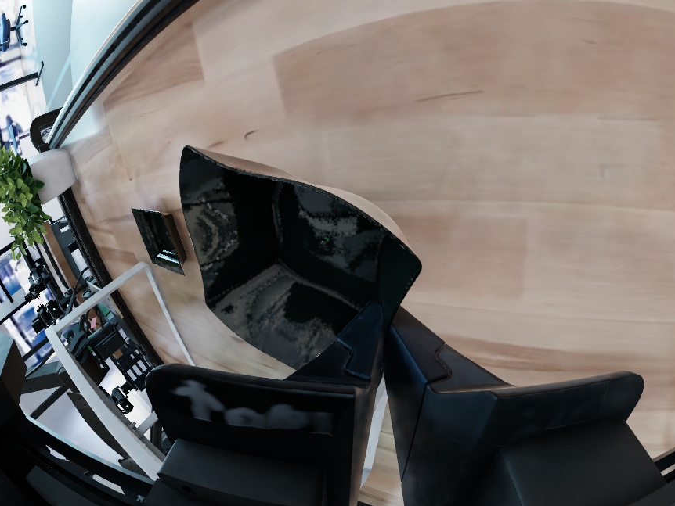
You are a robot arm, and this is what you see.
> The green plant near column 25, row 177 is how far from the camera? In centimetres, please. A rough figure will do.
29 centimetres
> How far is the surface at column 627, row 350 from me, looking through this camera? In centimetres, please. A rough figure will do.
11 centimetres
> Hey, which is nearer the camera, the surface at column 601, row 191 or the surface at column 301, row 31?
the surface at column 601, row 191
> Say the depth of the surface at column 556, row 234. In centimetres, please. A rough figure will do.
11 centimetres
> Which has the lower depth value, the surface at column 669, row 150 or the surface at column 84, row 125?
the surface at column 669, row 150
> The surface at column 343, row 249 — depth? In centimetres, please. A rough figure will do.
12 centimetres
